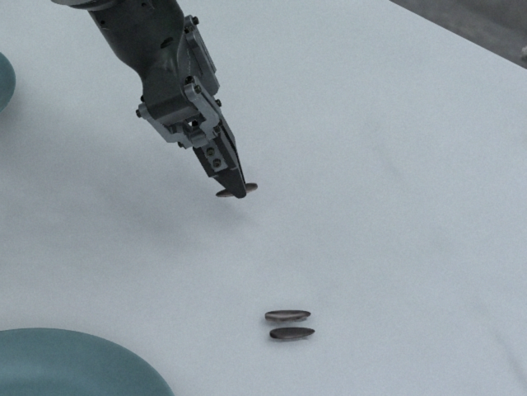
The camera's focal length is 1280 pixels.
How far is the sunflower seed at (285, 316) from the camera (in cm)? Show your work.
Real span: about 2.8 cm
Endpoints: (265, 316), (308, 316)
Span in pixels = 308 - 265 = 43 px
Distance = focal length * real span / span in pixels = 1280 * 2.8 / 43 = 83.3 cm
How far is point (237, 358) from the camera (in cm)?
79.0
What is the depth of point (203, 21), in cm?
112.8
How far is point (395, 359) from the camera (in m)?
0.79
